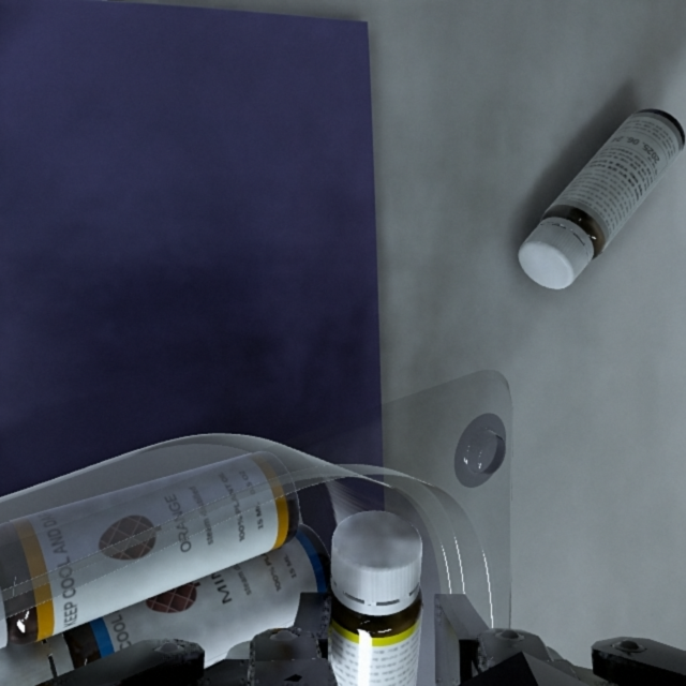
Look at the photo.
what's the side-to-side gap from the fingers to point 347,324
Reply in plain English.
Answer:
Roughly 0.8 cm left for point 347,324.
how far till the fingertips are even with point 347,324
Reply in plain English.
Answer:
Point 347,324: 1.9 cm.
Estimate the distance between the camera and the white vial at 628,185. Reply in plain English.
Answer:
The camera is 22.6 cm from the white vial at 628,185.
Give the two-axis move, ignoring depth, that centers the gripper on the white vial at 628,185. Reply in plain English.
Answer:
I'd say 8.8 cm right and 13.2 cm up.
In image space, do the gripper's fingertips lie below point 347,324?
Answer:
Yes.
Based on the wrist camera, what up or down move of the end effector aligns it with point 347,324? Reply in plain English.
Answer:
Offset is 7.9 cm up.
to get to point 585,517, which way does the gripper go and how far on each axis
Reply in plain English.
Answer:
10.2 cm right, 0.9 cm up and 14.5 cm forward, relative to the hand.
